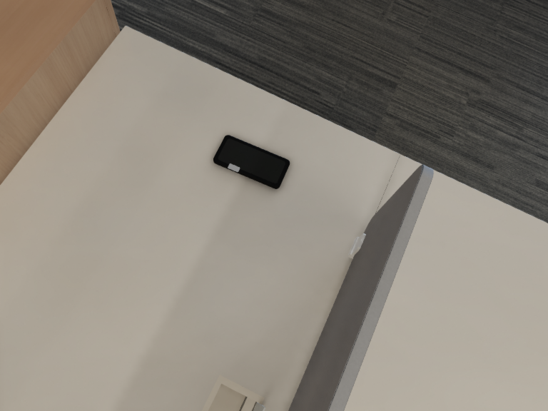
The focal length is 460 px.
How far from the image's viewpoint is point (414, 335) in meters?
0.89

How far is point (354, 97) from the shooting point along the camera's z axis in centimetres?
195.7

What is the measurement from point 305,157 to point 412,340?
428mm

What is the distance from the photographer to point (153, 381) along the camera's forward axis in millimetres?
817

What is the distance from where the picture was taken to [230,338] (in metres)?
0.85

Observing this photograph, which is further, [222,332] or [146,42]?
[146,42]

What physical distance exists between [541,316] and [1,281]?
41.21 inches

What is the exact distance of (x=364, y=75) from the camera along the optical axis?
78.80 inches

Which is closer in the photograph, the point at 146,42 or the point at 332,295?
the point at 332,295

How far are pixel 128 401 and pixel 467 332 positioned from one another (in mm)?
644

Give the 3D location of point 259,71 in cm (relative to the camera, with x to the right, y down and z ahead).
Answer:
(-6.2, -56.6, 195.4)

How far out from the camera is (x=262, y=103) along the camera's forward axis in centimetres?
103.6

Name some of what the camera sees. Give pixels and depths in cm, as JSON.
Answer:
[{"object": "black phone", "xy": [243, 155], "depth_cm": 97.7}]

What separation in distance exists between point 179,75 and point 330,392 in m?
0.76

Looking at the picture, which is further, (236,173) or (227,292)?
(236,173)

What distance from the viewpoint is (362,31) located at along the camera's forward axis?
82.00 inches

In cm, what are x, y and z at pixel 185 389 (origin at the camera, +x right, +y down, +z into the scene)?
(-15.7, 32.6, 81.8)

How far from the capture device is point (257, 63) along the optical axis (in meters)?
1.97
